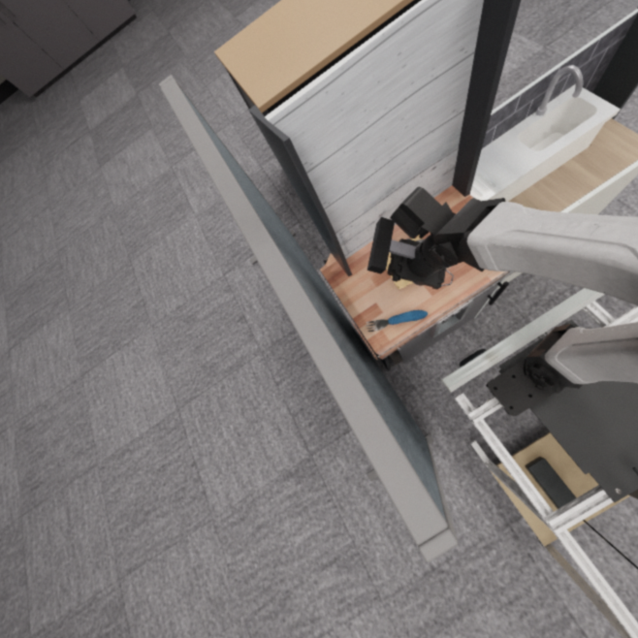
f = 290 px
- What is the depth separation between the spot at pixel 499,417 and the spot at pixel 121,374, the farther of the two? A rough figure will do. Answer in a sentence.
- The spot at pixel 121,374 is farther by 2 ft.
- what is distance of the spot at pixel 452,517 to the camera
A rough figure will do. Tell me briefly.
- Close to 3 ft.
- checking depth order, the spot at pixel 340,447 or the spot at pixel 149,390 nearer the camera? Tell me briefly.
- Closer: the spot at pixel 340,447
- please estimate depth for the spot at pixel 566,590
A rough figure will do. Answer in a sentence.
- It's 3 ft away.
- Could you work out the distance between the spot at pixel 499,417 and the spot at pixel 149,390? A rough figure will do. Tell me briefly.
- Straight line: 5 ft.
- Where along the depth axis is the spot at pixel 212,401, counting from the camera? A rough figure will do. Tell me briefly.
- Roughly 5 ft from the viewpoint.
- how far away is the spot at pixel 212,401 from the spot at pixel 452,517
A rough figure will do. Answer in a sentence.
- They're about 4 ft apart.
